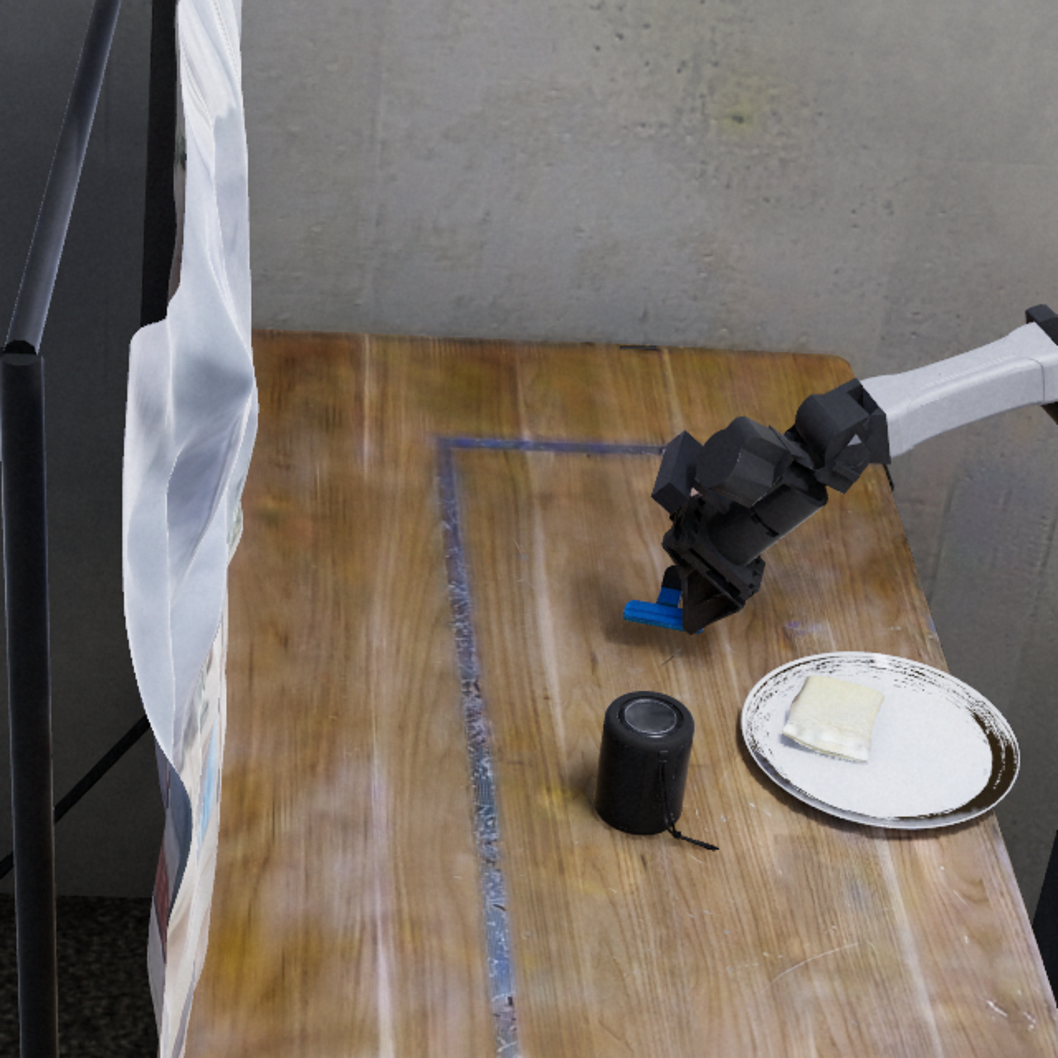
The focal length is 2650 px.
Input: Hey, how wide's the pale yellow sponge? Measure in metres. Answer in JSON.
Output: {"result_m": 0.08}
Input: How far is it from the pale yellow sponge at (820, 716) over to the white plate at (953, 738)? Measure in metres. Answer in JSON.
Output: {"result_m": 0.14}
